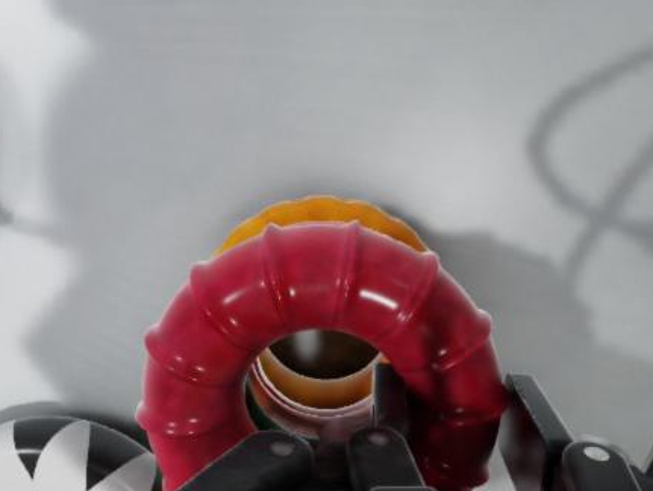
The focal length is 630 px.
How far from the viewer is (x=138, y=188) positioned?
0.721ft

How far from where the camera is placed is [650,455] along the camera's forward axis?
233 mm

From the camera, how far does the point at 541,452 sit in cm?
13.2

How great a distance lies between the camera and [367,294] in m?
0.144

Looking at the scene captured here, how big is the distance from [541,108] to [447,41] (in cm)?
3.8

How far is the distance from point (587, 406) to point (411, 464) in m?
0.143

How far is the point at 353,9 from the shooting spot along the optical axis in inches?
7.96

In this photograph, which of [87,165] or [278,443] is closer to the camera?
[278,443]

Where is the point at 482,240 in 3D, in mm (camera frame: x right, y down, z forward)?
(55, -2, 217)

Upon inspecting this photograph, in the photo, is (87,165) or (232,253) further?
(87,165)

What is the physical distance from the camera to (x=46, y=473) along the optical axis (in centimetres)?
22.0

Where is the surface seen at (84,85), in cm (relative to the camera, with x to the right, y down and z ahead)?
(-8.2, -5.4, 21.3)

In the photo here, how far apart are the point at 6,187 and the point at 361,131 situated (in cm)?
12.5

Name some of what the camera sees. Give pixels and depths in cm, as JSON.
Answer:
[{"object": "red ring", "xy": [191, 356], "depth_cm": 14.9}]

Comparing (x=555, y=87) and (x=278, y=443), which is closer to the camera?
(x=278, y=443)

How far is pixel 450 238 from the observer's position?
0.218 m

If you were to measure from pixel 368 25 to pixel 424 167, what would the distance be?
5.0cm

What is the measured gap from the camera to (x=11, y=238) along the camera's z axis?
226mm
